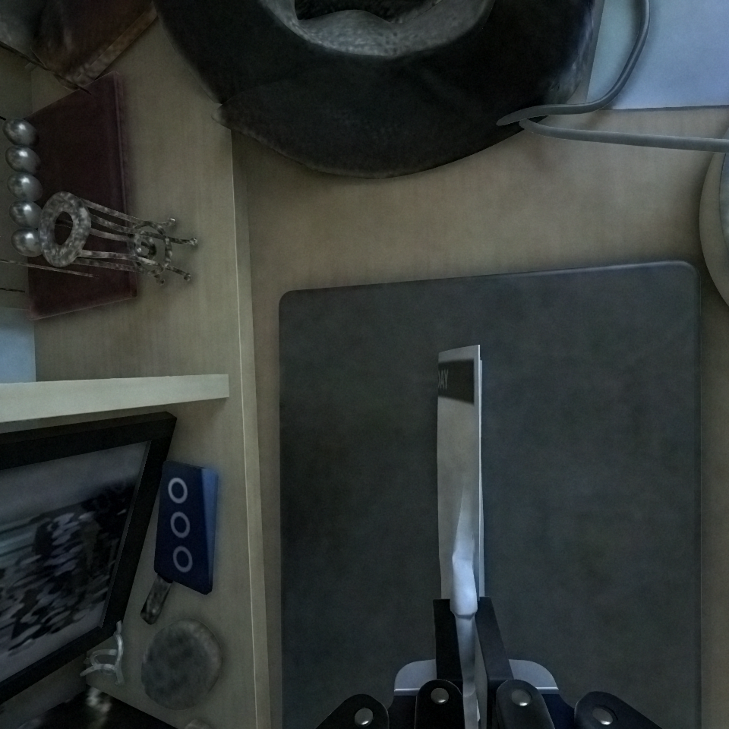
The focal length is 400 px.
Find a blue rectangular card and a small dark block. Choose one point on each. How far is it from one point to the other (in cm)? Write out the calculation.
Blue rectangular card: pixel (187, 515), depth ≈ 30.8 cm
Small dark block: pixel (149, 607), depth ≈ 31.8 cm
Gap across the image ≈ 8.5 cm
Depth gap = 31.8 - 30.8 = 1.0 cm
Distance = √(gap across the image² + depth gap²) = √(8.5² + 1.0²) = 8.6 cm
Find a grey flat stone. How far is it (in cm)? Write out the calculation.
Pixel: (195, 659)
Edges: (153, 637), (209, 693)
Size in pixels = √((209 - 153)² + (693 - 637)²) = 79 px
Real size ≈ 6.2 cm
Depth = focal length × real size / size in pixels = 400 × 6.2 / 79 = 31.4 cm
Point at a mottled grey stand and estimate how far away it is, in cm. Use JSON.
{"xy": [61, 200], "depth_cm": 24.2}
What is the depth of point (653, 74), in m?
0.21
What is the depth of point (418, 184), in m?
0.26
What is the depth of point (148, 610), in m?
0.32
